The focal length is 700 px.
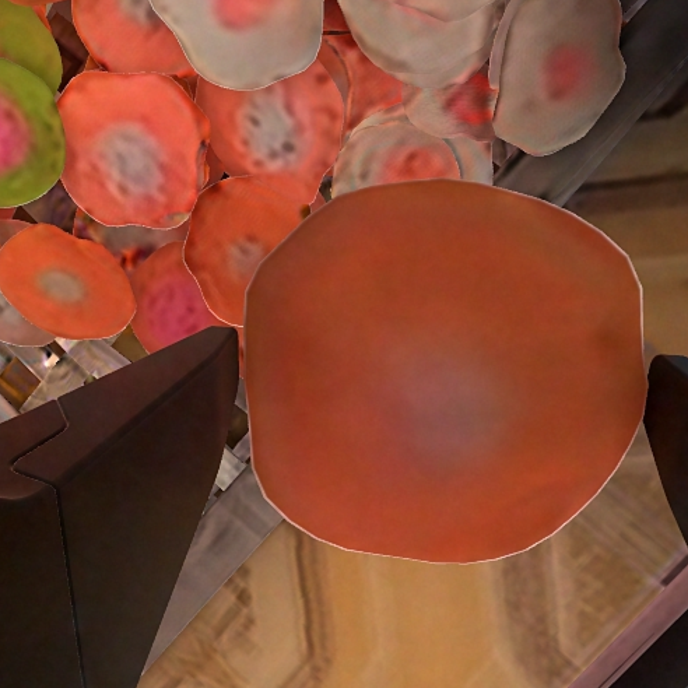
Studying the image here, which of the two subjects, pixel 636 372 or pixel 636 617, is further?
pixel 636 617

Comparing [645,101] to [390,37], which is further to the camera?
[645,101]

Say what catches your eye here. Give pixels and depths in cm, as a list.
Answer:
- orange disc [87,284]: 32.3 cm
- white disc [269,16]: 25.8 cm

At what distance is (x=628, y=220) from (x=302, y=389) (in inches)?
10.29

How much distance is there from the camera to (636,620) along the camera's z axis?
0.355m

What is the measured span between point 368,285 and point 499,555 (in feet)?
0.160

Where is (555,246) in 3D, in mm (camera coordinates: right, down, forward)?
(30, -14, 99)

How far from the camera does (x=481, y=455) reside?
0.359ft

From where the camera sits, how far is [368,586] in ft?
1.212

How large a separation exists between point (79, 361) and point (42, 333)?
0.022m

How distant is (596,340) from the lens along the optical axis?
4.04 inches

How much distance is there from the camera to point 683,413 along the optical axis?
94 mm

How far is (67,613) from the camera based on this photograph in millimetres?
63

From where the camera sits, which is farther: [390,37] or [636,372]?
[390,37]

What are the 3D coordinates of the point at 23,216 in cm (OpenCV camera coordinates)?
(-16.7, -6.7, 36.1)

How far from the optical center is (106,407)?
7.3 cm

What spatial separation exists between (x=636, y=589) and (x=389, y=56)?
275 millimetres

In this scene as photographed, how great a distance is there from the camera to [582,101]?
0.284 m
